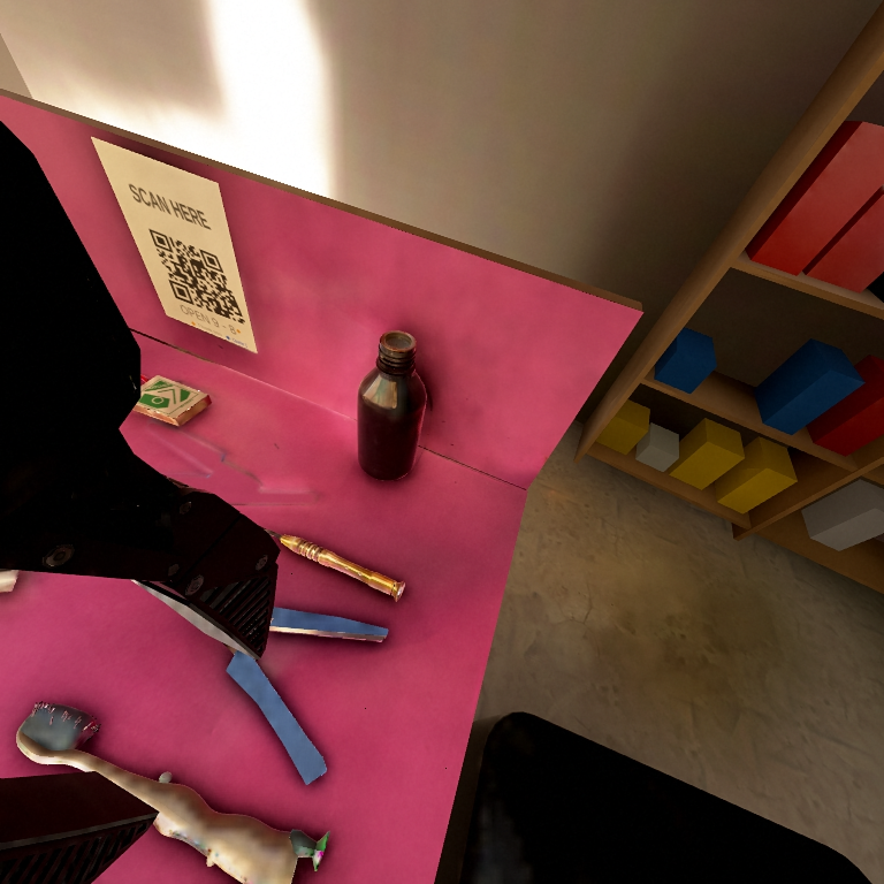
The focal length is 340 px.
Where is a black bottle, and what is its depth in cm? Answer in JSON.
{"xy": [389, 459], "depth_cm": 27.4}
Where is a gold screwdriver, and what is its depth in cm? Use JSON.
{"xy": [363, 573], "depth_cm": 23.4}
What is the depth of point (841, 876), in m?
0.501
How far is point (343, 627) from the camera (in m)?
0.213
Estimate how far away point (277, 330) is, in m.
0.295
